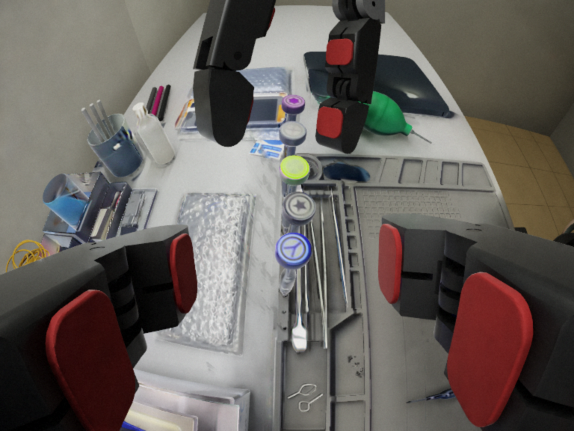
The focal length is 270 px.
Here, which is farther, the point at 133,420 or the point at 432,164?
the point at 432,164

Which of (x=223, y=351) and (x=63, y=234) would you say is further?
(x=63, y=234)

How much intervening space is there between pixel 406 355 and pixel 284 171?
201 mm

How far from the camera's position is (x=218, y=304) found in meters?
0.233

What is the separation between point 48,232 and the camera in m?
0.243

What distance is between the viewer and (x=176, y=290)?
0.333 ft

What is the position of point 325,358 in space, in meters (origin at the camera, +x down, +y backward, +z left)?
(0.128, -0.215, -0.035)

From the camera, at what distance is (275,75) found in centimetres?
43.9

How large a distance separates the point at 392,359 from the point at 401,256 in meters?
0.169

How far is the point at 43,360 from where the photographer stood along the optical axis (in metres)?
0.028

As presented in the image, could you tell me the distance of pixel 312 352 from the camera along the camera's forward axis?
0.218 metres

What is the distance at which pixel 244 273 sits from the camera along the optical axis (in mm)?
259

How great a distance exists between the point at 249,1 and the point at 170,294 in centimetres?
18.2

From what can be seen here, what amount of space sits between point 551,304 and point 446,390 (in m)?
0.241

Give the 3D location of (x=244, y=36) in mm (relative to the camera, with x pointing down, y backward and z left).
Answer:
(-120, -150, 28)

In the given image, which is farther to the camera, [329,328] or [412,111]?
[412,111]

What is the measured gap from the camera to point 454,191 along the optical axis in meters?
0.302
